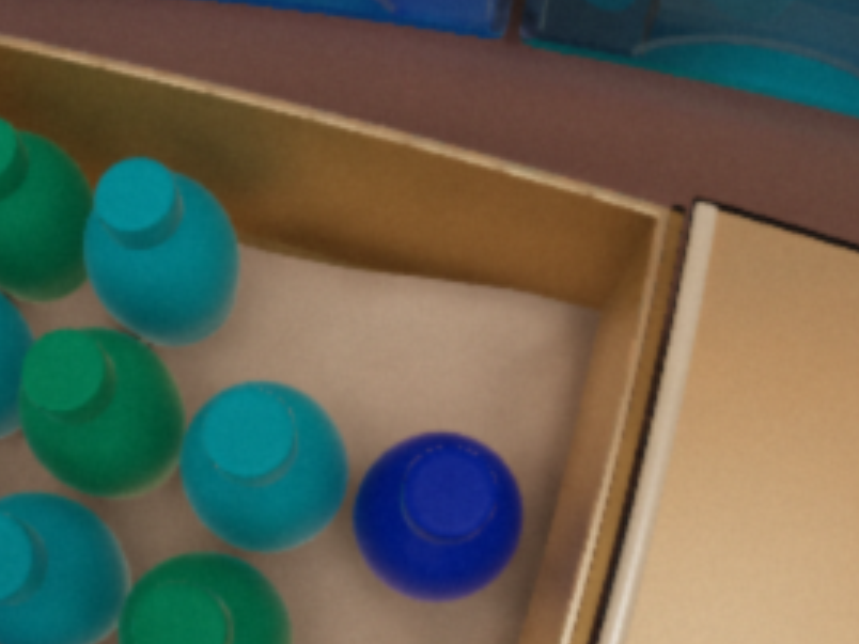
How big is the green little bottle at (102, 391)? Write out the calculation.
Real size: about 2.8 cm
Endpoints: (102, 326), (102, 496)
Size in the image = 496 - 326 = 170 px
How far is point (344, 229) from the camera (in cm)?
18.3
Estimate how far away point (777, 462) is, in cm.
12.5
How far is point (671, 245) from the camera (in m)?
0.142
